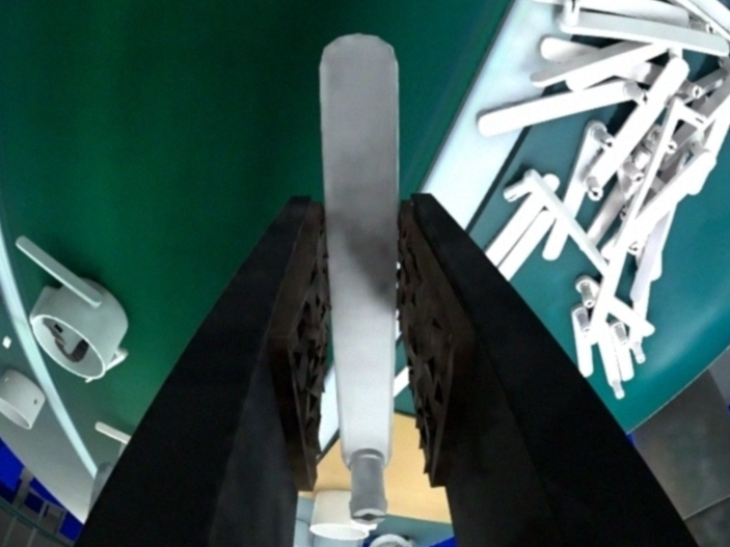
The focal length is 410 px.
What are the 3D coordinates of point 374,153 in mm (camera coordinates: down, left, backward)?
(-21, -2, -69)

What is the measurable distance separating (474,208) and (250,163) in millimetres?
149

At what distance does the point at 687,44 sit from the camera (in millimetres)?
143

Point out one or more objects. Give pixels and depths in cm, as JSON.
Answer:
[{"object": "white housing", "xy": [55, 317], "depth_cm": 28.3}, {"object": "white stick", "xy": [358, 193], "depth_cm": 7.2}]

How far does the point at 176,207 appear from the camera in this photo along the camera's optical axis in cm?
27.8

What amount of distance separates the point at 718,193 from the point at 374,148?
311mm

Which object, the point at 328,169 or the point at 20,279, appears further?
the point at 20,279

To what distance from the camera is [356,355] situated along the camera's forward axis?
86 mm

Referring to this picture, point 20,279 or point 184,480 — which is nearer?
point 184,480

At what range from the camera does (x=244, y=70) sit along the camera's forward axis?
214mm

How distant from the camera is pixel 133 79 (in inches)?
8.53

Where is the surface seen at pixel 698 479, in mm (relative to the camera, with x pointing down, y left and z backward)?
(251, -404, -331)

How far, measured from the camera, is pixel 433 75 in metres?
0.211

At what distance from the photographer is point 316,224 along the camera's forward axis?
63 millimetres

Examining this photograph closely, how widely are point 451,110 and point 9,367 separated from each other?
0.721 m

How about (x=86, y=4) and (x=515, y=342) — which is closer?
(x=515, y=342)

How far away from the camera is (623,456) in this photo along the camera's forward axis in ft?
0.068

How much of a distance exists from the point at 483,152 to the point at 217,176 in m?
0.175
